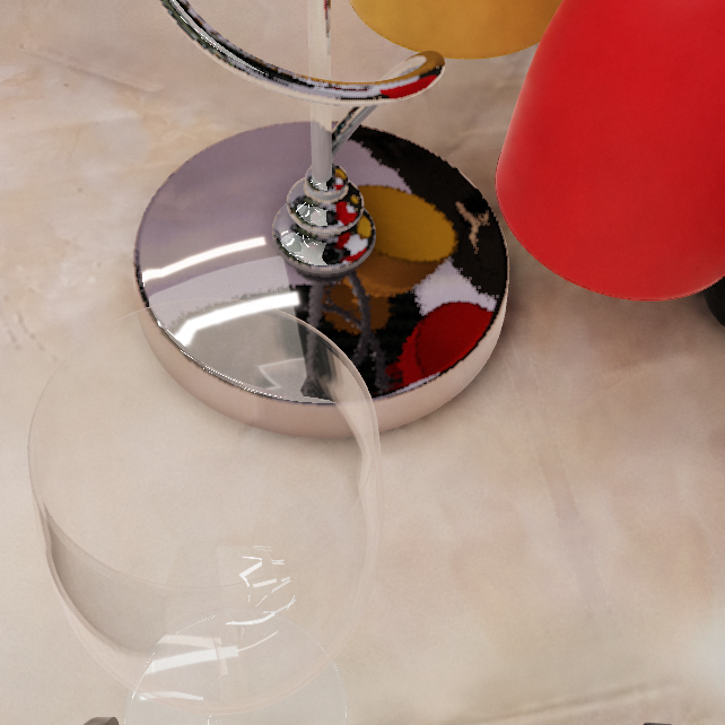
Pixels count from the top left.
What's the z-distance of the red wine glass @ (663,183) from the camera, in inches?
The red wine glass @ (663,183) lies at roughly 11.6 in from the camera.
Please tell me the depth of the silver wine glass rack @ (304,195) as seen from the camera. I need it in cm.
Relative to the camera, the silver wine glass rack @ (304,195) sits at a depth of 39.0 cm.
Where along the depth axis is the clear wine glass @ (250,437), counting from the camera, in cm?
The z-distance from the camera to the clear wine glass @ (250,437) is 26.5 cm.
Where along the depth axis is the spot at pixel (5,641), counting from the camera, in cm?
The camera sees the spot at pixel (5,641) at a depth of 33.9 cm.
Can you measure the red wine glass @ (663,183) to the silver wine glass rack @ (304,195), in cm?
The red wine glass @ (663,183) and the silver wine glass rack @ (304,195) are 13.8 cm apart.
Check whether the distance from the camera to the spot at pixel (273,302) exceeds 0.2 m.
yes
